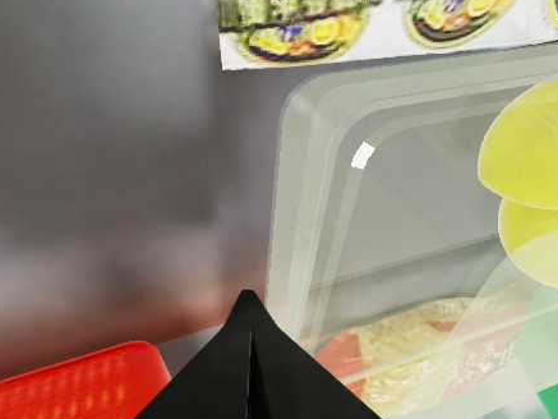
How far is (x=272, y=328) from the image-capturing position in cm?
10.0

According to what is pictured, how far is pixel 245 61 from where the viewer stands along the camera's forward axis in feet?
0.39

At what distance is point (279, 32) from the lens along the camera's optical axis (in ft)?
0.39

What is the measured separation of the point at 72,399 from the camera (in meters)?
0.17

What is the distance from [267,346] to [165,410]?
0.03 meters

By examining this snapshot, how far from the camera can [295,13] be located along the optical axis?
116mm

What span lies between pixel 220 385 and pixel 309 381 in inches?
0.70

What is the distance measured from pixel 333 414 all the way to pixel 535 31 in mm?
167

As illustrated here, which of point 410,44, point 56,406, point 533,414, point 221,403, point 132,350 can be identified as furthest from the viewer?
point 533,414

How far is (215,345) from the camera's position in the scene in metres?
0.09

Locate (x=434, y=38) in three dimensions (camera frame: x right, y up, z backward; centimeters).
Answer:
(5.6, 6.3, -14.3)

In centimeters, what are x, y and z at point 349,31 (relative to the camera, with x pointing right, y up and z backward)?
(2.3, 6.0, -12.7)

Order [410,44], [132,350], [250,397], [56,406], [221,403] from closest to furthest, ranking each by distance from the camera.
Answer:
1. [221,403]
2. [250,397]
3. [410,44]
4. [56,406]
5. [132,350]

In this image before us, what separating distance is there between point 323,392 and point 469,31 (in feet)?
0.46

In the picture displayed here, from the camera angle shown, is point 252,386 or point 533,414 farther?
point 533,414

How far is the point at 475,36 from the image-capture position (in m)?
0.15

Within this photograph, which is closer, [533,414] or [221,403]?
[221,403]

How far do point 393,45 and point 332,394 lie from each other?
0.12m

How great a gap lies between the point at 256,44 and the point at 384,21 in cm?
4.6

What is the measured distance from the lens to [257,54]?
12.0cm

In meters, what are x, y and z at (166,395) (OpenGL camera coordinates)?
(-0.021, -0.035, -0.067)

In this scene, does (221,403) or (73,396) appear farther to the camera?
(73,396)

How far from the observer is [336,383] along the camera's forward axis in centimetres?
7.5
